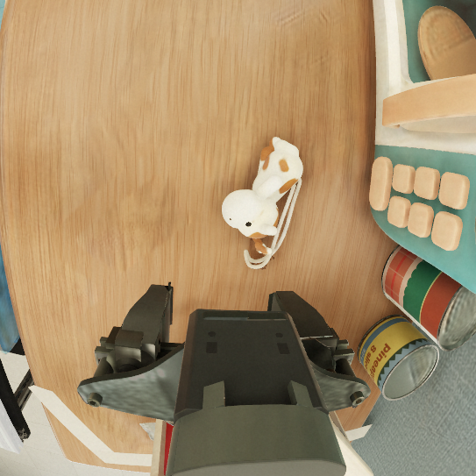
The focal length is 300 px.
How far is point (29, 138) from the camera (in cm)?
18.6
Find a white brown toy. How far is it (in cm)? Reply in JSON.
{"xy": [262, 212], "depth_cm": 17.5}
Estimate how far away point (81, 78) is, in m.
0.177
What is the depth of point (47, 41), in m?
0.168
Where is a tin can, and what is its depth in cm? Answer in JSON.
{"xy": [387, 344], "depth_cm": 20.5}
